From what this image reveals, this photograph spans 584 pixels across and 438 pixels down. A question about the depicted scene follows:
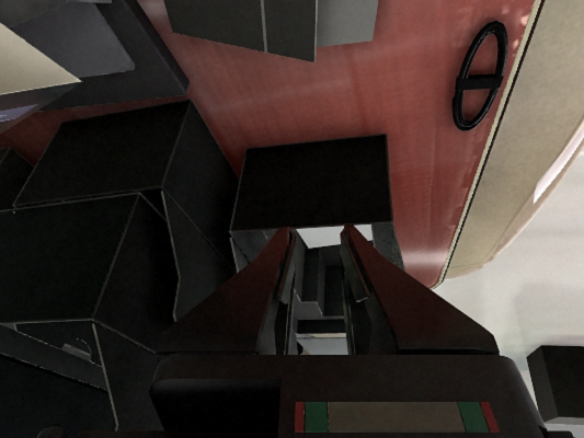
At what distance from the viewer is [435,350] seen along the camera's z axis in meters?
0.077

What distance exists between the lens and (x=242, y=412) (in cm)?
8.0

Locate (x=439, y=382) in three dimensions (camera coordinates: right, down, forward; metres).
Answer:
(0.027, 0.029, 0.071)

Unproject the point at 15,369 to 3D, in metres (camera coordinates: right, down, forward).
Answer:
(-0.156, 0.085, 0.236)

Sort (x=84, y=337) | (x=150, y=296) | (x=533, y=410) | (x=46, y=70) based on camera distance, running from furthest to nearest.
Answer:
(x=84, y=337), (x=150, y=296), (x=46, y=70), (x=533, y=410)

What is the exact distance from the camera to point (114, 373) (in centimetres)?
18.0

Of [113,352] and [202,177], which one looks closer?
[113,352]

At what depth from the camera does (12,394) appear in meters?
0.228

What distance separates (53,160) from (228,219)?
0.358 feet

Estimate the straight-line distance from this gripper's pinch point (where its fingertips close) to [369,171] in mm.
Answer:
97

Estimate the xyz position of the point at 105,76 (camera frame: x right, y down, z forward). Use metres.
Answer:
(-0.101, -0.078, 0.224)

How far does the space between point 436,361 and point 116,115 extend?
244 millimetres

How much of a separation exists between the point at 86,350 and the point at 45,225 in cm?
9.9

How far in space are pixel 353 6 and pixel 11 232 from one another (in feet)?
0.683

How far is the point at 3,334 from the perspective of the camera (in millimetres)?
233

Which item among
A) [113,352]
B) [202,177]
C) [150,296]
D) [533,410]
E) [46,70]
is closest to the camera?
[533,410]

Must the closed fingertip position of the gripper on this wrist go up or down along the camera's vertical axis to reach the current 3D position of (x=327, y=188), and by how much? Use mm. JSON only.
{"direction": "up", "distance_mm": 27}

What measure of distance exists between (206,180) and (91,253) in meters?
0.082

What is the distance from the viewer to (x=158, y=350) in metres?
0.080

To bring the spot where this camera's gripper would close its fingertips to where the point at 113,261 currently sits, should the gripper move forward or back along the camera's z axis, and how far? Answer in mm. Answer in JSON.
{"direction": "forward", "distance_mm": 31}

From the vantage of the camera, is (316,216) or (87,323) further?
(87,323)

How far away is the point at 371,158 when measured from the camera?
0.244 m

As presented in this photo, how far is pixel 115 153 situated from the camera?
23.2 centimetres

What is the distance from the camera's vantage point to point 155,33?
208 mm

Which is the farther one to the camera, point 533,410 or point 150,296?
point 150,296

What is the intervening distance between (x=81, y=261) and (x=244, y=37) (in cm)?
12.9

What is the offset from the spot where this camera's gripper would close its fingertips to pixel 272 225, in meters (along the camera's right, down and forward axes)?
(-0.022, -0.006, 0.075)
